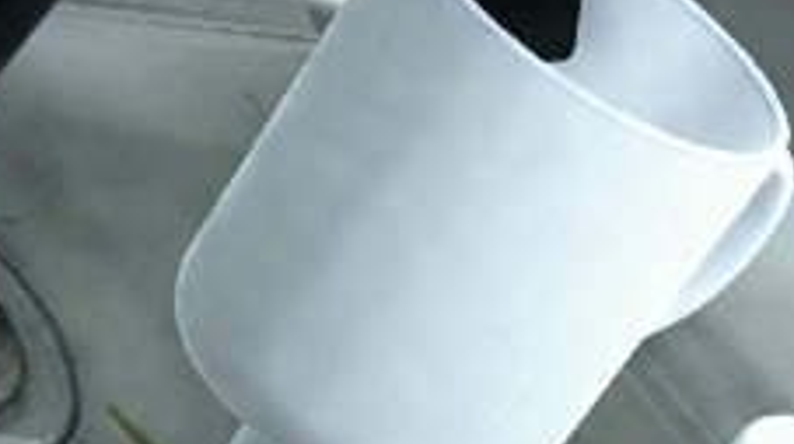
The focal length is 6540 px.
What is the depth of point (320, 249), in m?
1.126
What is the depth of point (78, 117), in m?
1.502
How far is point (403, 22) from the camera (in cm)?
111.7
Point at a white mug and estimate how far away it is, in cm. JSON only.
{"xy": [624, 173], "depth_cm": 111.2}
